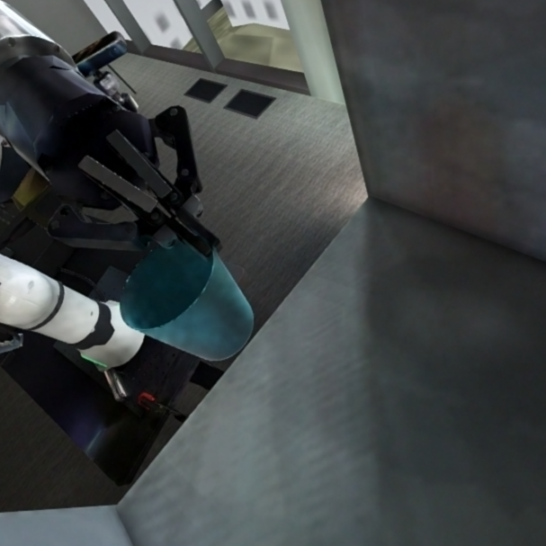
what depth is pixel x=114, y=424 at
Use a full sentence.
From where the picture was taken, pixel x=114, y=424 is about 890 mm away.
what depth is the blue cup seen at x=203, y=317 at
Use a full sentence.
From where the picture was taken, the blue cup seen at x=203, y=317 is about 226 mm away.
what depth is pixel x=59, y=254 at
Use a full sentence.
From where the picture was taken, pixel x=59, y=254 is about 1277 mm away.
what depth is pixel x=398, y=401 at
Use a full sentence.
From where the picture was taken, pixel x=398, y=401 is about 164 mm away.
